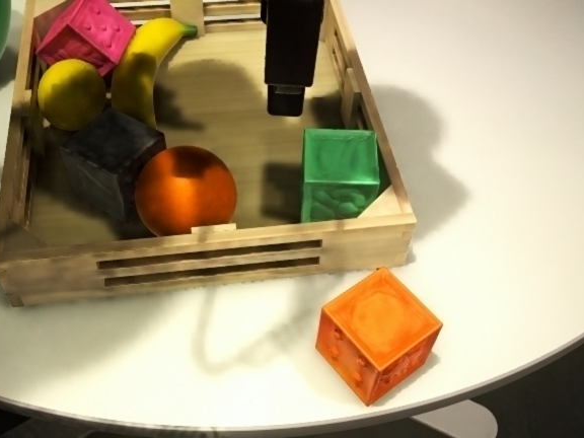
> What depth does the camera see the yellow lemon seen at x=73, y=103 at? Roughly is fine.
~21 in
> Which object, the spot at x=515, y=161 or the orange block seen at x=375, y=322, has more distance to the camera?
the spot at x=515, y=161
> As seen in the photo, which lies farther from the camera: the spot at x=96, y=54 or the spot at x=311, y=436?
the spot at x=311, y=436
